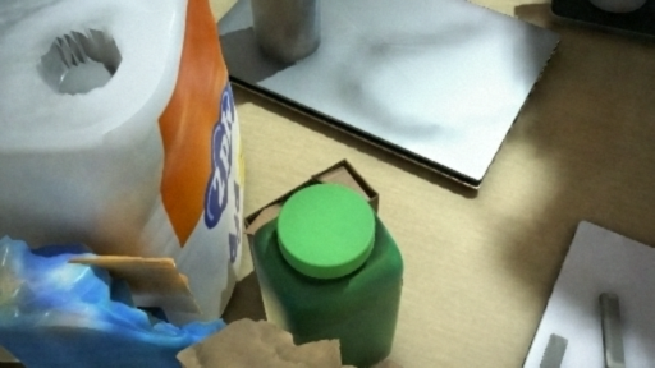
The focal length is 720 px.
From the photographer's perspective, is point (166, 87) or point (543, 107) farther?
point (543, 107)

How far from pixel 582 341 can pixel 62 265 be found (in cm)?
41.9

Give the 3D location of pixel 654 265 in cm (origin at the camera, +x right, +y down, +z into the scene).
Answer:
(29.0, 7.2, 63.5)

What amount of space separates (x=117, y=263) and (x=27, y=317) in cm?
6.0

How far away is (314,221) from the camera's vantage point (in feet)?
1.48

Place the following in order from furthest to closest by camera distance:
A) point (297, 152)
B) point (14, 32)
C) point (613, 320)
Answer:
point (297, 152), point (613, 320), point (14, 32)

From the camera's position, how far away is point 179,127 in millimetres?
431

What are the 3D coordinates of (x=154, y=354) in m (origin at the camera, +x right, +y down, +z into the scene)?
(-0.099, 0.098, 0.410)

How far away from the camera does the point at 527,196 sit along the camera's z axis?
693mm

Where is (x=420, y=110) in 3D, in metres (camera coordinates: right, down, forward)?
(0.094, -0.075, 0.728)

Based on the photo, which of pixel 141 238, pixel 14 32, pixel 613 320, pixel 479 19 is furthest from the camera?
pixel 479 19

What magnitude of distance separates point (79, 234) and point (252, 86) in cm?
36.2

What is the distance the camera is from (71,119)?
377 mm

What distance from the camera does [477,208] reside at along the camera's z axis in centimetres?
68.6

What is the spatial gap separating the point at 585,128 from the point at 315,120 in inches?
11.02

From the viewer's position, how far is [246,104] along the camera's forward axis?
0.77 meters

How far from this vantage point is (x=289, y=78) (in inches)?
29.77

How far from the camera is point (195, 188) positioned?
1.675ft

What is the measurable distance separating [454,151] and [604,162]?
15.4 cm

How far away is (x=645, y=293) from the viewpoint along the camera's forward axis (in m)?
0.62

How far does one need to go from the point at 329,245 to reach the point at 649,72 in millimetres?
515

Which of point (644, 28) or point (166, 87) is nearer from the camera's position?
point (166, 87)

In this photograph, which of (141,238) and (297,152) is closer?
(141,238)
